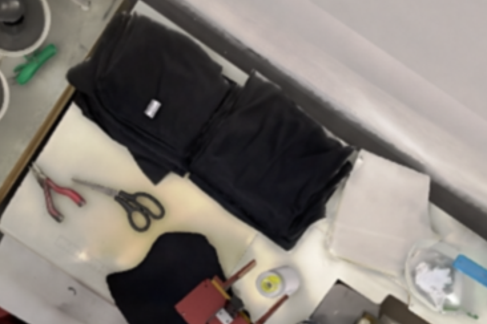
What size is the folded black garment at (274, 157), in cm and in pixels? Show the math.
Actual size ≈ 21.9 cm
Opposite edges: (222, 120), (320, 191)
Size in pixels = √((320 - 222)² + (191 - 120)²) = 121 px
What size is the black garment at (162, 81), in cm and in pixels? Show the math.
Actual size ≈ 20.7 cm
Opposite edges: (113, 51), (212, 112)
Size in pixels = √((212 - 113)² + (112 - 51)²) = 116 px
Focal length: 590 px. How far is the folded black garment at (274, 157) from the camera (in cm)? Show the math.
Depth = focal length × actual size / size in pixels = 590 × 21.9 / 121 = 106.8 cm
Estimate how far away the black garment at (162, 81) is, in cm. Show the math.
Depth = focal length × actual size / size in pixels = 590 × 20.7 / 116 = 105.3 cm
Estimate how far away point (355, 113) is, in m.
1.065
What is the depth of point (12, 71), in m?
1.137
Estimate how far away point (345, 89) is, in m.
0.950
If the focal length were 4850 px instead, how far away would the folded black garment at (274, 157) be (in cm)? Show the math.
Depth = focal length × actual size / size in pixels = 4850 × 21.9 / 121 = 877.8 cm
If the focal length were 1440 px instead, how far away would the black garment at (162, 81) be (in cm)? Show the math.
Depth = focal length × actual size / size in pixels = 1440 × 20.7 / 116 = 257.0 cm
